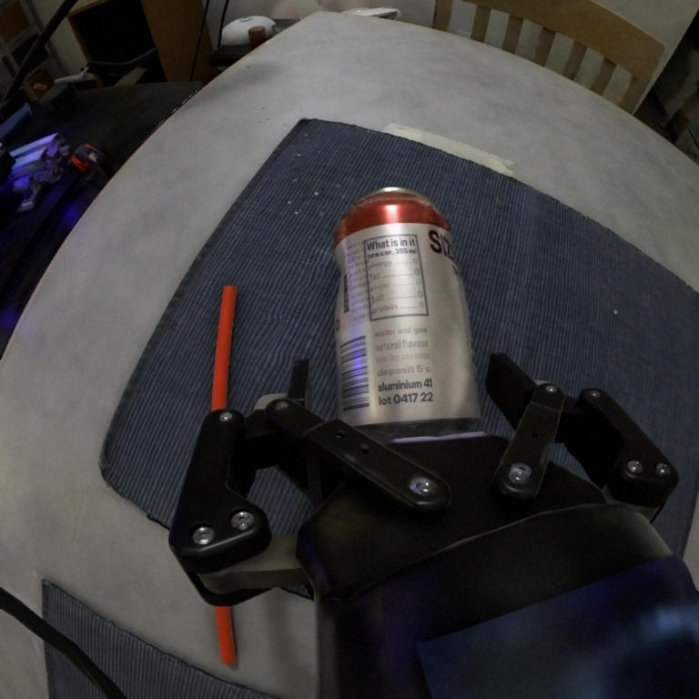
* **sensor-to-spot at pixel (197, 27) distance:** 1022 mm
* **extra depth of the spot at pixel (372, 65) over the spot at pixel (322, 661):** 268 mm
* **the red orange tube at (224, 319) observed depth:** 192 mm
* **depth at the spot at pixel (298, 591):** 153 mm
